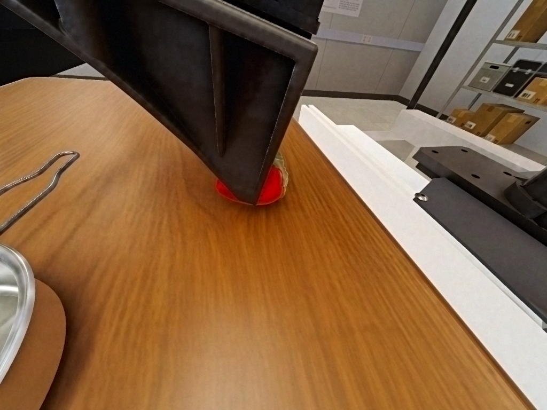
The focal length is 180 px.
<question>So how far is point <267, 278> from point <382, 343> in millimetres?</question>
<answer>~58 mm.</answer>
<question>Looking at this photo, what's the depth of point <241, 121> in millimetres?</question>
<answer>~71 mm.</answer>
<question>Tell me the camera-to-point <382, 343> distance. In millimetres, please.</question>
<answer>~79 mm.</answer>
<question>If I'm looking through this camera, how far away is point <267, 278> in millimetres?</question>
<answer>~94 mm.</answer>
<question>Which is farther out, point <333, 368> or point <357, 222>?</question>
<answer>Point <357, 222>.</answer>
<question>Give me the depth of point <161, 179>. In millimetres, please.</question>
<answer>~140 mm.</answer>
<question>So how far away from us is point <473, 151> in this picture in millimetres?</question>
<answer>~185 mm.</answer>
